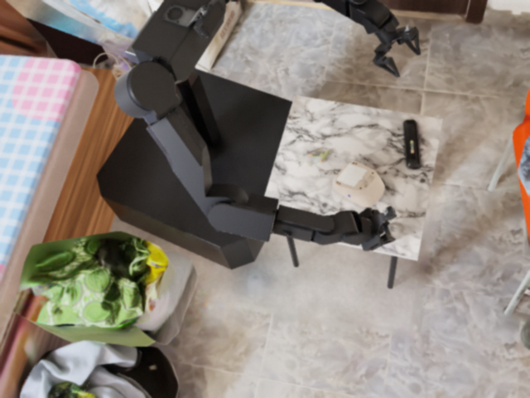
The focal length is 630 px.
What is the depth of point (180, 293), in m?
2.131
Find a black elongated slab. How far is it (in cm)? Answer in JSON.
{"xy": [411, 162], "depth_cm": 186.1}
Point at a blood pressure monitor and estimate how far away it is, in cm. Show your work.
Position in the image: (373, 187)
Opposite edges: (340, 171), (380, 197)
Apparent size = √((380 - 340)² + (197 - 171)²) = 48 px
Actual size ≈ 14.0 cm
Distance from the camera = focal length · actual size / apparent size = 630 · 14.0 / 48 = 183.8 cm
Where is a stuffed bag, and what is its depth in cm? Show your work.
Position in the image: (166, 320)
Opposite edges: (153, 339), (185, 256)
Apparent size = √((185 - 153)² + (339 - 256)²) = 89 px
Actual size ≈ 28.9 cm
Distance from the camera = focal length · actual size / apparent size = 630 · 28.9 / 89 = 204.6 cm
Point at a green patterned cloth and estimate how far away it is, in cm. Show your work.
Position in the image: (112, 297)
Opposite edges: (24, 264), (148, 303)
Apparent size = √((148 - 24)² + (303 - 264)²) = 130 px
Actual size ≈ 39.3 cm
Distance from the camera = focal length · actual size / apparent size = 630 · 39.3 / 130 = 190.5 cm
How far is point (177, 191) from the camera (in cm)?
217.6
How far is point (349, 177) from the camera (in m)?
1.834
